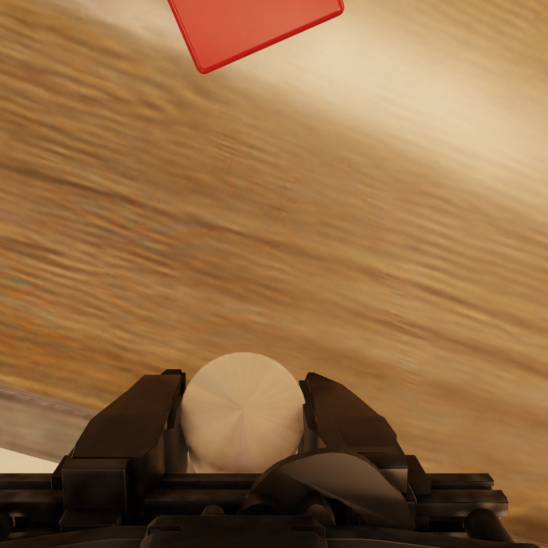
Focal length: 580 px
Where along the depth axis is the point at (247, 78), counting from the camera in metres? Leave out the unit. 0.229
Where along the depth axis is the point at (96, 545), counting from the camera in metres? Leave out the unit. 0.089
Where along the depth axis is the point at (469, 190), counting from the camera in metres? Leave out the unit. 0.253
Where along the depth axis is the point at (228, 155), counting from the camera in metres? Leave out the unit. 0.241
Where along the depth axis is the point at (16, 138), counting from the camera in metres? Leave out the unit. 0.233
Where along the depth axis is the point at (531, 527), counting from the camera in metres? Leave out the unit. 0.339
